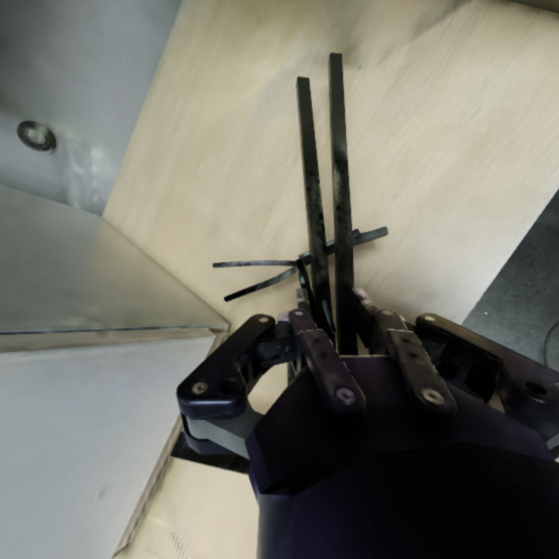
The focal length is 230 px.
- how far away is the black tripod seen at (310, 157) from the camera in this shot
- 8 inches.
- Say which is nearer to the lens: the surface at (412, 507) or the surface at (208, 258).
- The surface at (412, 507).
- What's the depth to the surface at (427, 330)?
- 4 inches.
- Give me the range from the camera to the surface at (457, 227).
- 7 inches.
- The surface at (395, 198): less than 3.8 inches from camera? Yes or no?
- No.
- Find the real distance, not the image one, between the surface at (492, 48) and the black tripod seen at (310, 157).
- 6 inches.
- Let me know the depth of the surface at (492, 48).
- 8 inches.
- Compute the depth of the surface at (2, 330) in camera coordinates.
- 5 inches.
